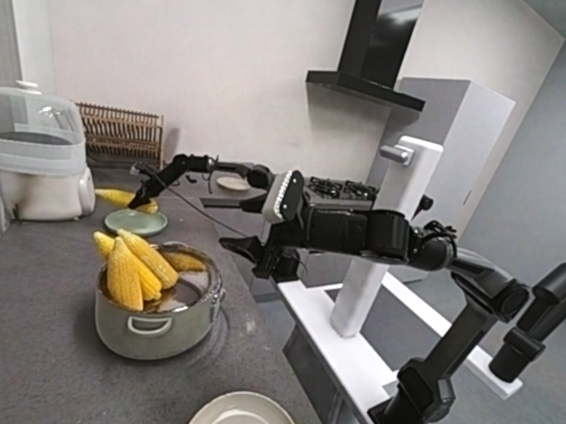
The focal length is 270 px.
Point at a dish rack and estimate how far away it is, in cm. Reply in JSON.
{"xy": [108, 155], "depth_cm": 150.7}
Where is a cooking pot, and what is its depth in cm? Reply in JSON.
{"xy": [192, 315], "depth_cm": 54.1}
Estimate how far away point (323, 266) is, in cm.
208.3
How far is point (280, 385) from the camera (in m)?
0.568
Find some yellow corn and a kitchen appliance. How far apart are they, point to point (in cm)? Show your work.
Yellow corn: pixel (127, 275), depth ≈ 53.3 cm
Kitchen appliance: pixel (50, 146), depth ≈ 80.4 cm
Gap in the image plane ≈ 50.4 cm
Depth gap = 80.4 − 53.3 = 27.1 cm
Straight-line distance = √(gap in the image plane² + depth gap²) = √(50.4² + 27.1²) = 57.2 cm
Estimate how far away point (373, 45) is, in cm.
180.1
